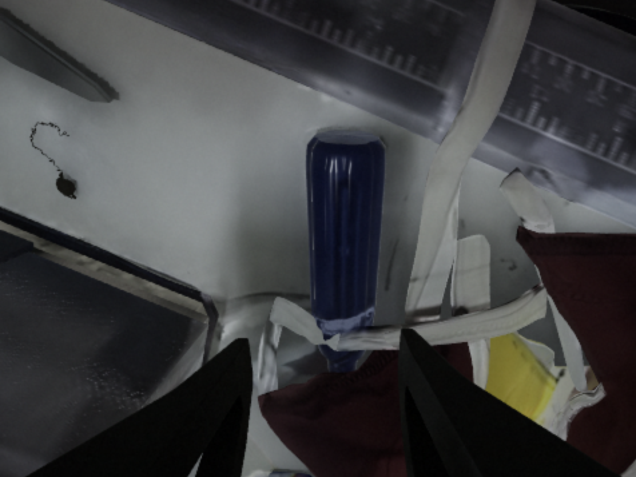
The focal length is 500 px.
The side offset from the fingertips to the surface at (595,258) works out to eight centimetres right.
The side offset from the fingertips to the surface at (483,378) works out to five centimetres right.
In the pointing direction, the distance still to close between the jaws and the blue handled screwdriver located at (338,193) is three centimetres.
